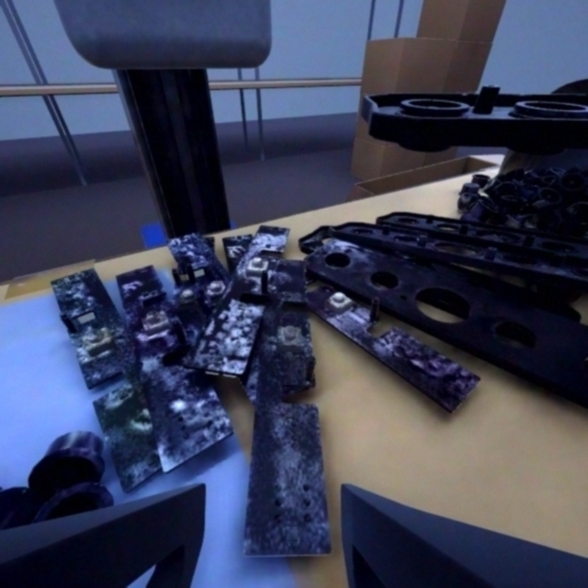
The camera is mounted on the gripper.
**The black plate at 491,310 within 6cm of the fingers' ends? Reply YES or NO.**
NO

**In this camera frame, is the point at 567,241 above or below where the gripper is pointing, i.e. should it move up or down?**
Up

**Please estimate the fingertips' distance from the long dark circuit board at 279,501. (Unit: centimeters)**
1.2cm

**how far till the fingertips are even with the circuit board at 220,335
(Unit: centimeters)**
4.7cm

**Is the gripper going to be short of the point at 567,241 even after moving 19cm in the direction it points? Reply YES or NO.**
NO

**What's the forward offset of the point at 14,385 from the fingertips along the tool axis, in centimeters?**
5.5cm

